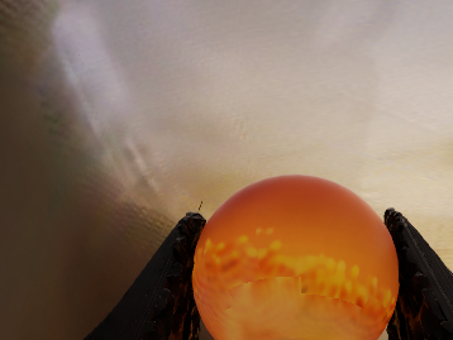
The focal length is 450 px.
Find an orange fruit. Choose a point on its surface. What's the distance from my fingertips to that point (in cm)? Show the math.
Where the fingertips would meet: pixel (293, 228), depth ≈ 11.0 cm
Orange fruit: pixel (277, 240), depth ≈ 8.2 cm
Forward = object depth − fingertip depth = 8.2 − 11.0 = -2.8 cm
Right of the fingertips ≈ -0.3 cm
Down from the fingertips ≈ -0.3 cm
Total distance = √(forward² + right² + down²) = √((-2.8)² + (-0.3)² + (-0.3)²) = 2.8 cm
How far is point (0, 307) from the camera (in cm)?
11.7
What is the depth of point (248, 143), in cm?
17.4
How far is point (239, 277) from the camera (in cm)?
8.2
